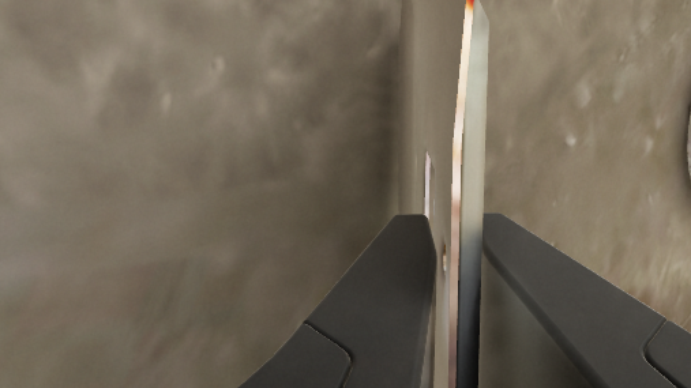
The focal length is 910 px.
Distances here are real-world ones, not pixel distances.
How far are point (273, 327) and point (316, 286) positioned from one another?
1.5cm

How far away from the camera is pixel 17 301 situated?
0.558ft

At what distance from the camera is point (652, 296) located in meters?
0.344

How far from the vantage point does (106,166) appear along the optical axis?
177mm

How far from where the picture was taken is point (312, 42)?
20.5cm

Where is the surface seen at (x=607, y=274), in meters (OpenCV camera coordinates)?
(0.091, 0.028, 0.318)

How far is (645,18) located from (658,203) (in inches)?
2.81

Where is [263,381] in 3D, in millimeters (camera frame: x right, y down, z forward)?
(-6, 14, 68)

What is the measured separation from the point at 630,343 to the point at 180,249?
5.23 inches

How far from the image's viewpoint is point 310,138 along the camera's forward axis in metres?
0.211

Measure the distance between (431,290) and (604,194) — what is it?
0.234 m

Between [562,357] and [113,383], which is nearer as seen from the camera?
[562,357]

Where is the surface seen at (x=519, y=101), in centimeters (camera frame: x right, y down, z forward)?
(5.1, -2.7, 26.3)

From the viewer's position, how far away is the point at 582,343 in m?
0.073

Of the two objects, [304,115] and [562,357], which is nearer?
[562,357]

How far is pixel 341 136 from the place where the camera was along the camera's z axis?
218 millimetres

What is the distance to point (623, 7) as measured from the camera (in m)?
0.291

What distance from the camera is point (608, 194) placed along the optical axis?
0.308 metres

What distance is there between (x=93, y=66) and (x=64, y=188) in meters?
0.024

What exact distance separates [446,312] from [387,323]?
46 millimetres
